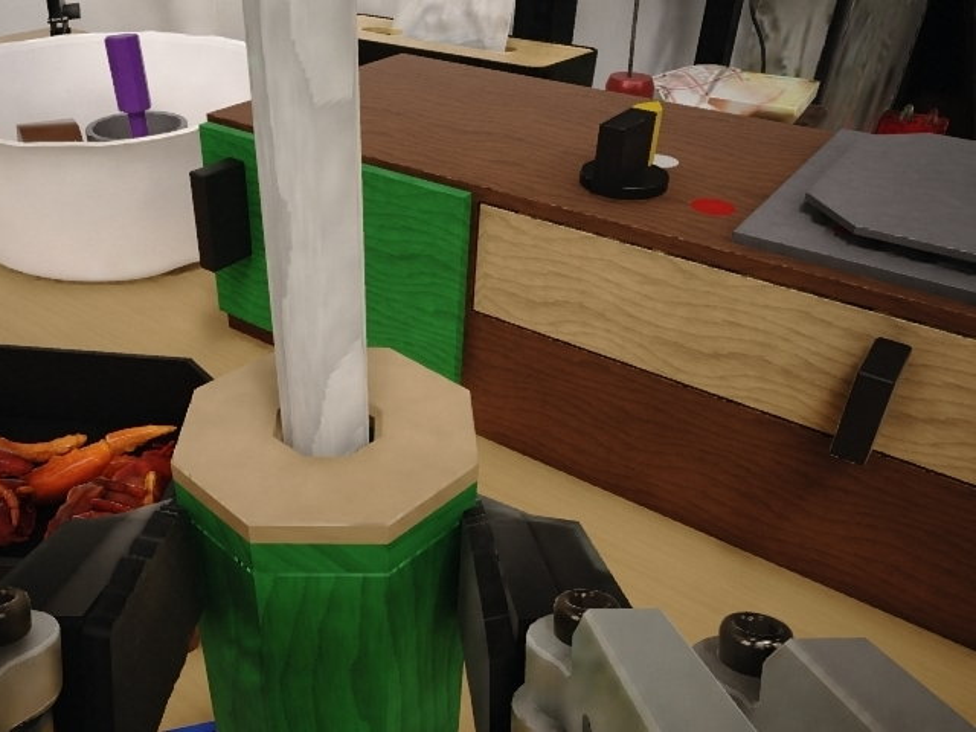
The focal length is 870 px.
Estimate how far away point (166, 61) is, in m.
0.628
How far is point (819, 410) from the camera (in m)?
0.279
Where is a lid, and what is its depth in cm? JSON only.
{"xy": [909, 199], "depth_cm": 28.4}
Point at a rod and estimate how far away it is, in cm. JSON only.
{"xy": [311, 92], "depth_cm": 8.5}
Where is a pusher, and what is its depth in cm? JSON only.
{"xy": [136, 86], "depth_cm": 48.4}
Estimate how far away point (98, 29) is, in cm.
104.4
